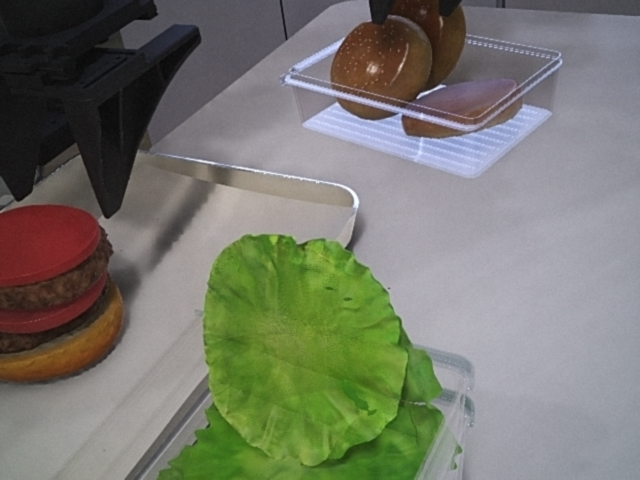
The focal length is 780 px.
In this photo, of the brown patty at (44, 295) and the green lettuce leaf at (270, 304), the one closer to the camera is the green lettuce leaf.
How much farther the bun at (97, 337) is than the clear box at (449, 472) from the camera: 0.137 m.
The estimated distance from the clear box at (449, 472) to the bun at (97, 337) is 0.232 m.
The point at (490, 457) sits 0.383 m from the camera.
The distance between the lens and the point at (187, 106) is 1.649 m.
